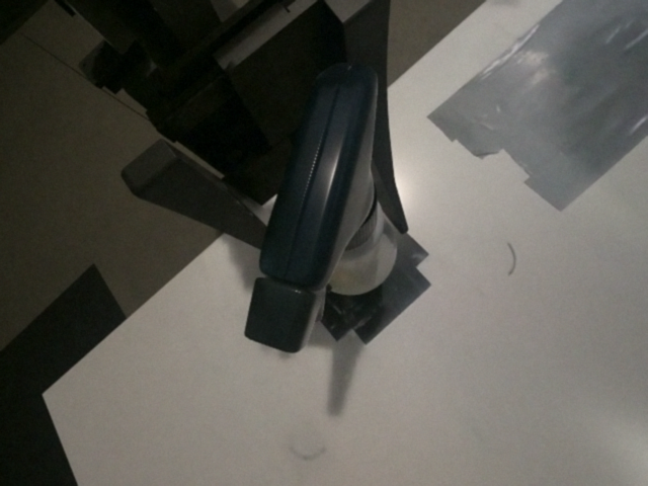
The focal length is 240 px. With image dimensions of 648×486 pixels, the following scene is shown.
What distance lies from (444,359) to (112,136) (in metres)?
1.953

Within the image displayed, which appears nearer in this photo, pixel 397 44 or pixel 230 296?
pixel 230 296

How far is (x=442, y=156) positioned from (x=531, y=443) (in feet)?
1.046

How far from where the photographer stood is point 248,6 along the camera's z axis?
8.2cm

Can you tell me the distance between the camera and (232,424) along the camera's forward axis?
292 millimetres

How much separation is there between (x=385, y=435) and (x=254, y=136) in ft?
1.029

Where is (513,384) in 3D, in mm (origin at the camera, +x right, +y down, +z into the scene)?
(196, 145, 251)

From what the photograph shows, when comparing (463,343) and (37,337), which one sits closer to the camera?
(463,343)

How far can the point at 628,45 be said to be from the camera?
0.294m

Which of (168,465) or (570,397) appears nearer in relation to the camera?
(570,397)

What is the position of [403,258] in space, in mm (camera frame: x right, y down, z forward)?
(95, 19, 293)

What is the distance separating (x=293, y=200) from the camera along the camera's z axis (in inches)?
2.37

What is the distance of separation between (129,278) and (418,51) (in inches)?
71.98

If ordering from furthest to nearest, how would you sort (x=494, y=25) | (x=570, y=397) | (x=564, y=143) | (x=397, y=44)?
(x=397, y=44) → (x=494, y=25) → (x=564, y=143) → (x=570, y=397)

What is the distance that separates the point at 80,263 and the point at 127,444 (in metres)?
1.454

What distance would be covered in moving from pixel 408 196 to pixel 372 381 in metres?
0.222

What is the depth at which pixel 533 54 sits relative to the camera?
1.024 feet

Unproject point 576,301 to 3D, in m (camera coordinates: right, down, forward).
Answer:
(0.264, 0.061, 0.255)

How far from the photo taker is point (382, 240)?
165 mm

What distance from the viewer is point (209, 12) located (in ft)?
0.337

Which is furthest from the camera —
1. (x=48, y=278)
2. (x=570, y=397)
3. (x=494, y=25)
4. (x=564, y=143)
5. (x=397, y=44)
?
(x=48, y=278)

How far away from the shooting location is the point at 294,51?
0.090 meters

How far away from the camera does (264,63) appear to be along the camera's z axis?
0.283ft
